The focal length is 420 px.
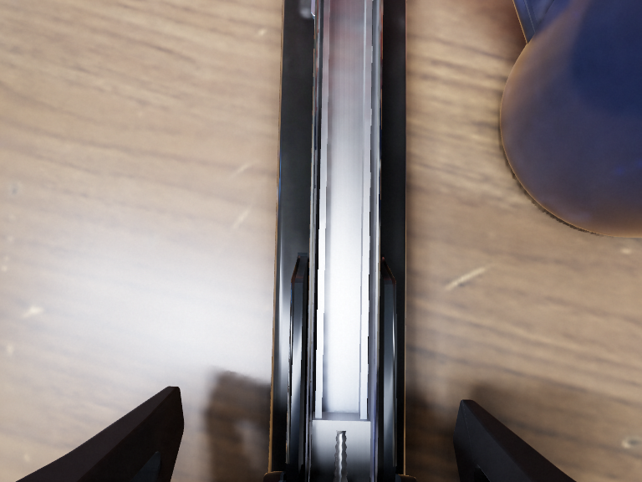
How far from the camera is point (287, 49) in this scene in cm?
12.0

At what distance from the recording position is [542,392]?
0.120 metres

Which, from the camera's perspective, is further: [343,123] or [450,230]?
[450,230]

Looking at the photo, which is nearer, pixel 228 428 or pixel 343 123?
pixel 343 123

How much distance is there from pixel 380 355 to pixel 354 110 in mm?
57

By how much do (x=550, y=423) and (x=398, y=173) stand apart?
82 millimetres

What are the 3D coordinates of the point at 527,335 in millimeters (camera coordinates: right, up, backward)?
(59, -27, -121)

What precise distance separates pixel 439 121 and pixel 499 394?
0.082m

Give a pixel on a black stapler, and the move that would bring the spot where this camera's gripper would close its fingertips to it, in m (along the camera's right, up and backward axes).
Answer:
[328,226], offset (0.002, 0.047, 0.009)

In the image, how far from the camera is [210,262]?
125 mm

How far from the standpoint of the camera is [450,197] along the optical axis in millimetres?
127

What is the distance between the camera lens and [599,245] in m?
0.124

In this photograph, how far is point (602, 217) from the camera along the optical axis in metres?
0.103

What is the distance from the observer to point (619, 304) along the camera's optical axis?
12.2 cm

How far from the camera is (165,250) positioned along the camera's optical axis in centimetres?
12.6

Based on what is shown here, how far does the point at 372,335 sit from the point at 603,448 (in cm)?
8.1

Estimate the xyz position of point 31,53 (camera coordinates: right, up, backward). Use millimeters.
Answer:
(-92, 60, -134)

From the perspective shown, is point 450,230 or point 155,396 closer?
point 155,396
